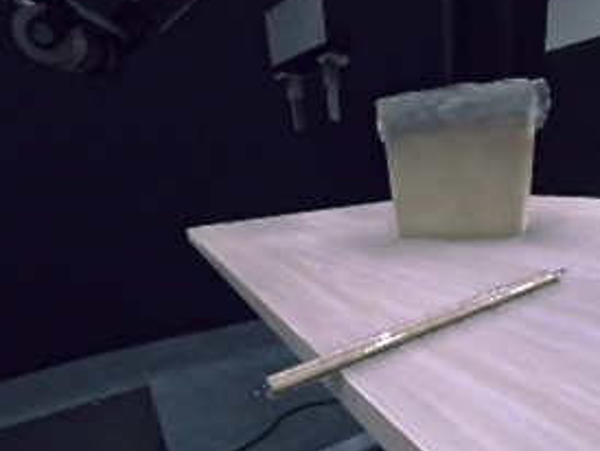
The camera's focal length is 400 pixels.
<question>i need the depth for point [425, 5]</question>
<answer>157.1 cm</answer>
<question>i need the depth for the cream coloured square bin at [436, 191]</question>
<answer>40.8 cm</answer>
<question>i need the depth for the container at [430, 106]</question>
<answer>38.5 cm</answer>
<question>i need the depth for point [261, 123]</question>
<answer>143.3 cm</answer>
<question>i need the depth for point [393, 421]</question>
<answer>12.7 cm</answer>
<question>i need the depth for point [106, 58]</question>
<answer>64.2 cm</answer>
